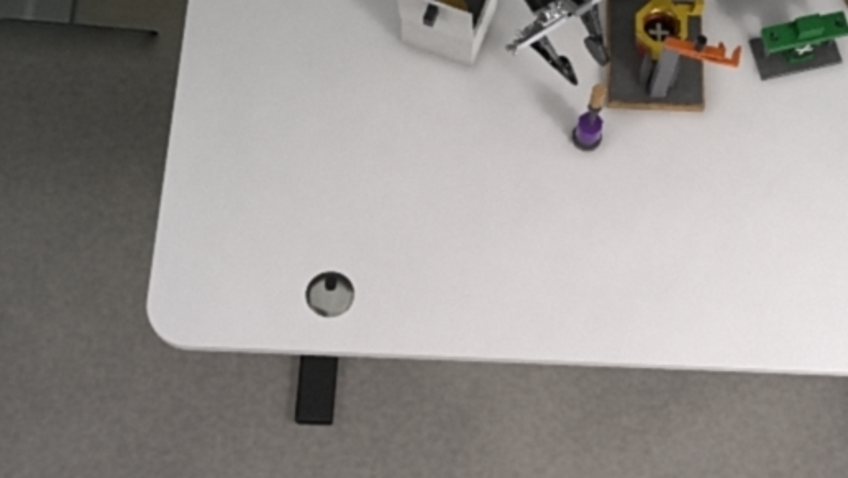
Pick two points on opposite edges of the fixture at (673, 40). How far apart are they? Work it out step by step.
Actual span: about 16.9 cm
Endpoints: (673, 0), (673, 111)
Span in the image = 111 - 0 = 111 px
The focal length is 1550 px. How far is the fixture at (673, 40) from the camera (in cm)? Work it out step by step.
Depth = focal length * actual span / span in the image = 1550 * 16.9 / 111 = 236.0 cm
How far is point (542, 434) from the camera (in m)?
2.938
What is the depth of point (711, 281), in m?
2.306
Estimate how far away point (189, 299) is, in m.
2.188
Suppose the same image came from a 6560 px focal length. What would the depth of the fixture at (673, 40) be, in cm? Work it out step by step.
Depth = focal length * actual span / span in the image = 6560 * 16.9 / 111 = 998.8 cm
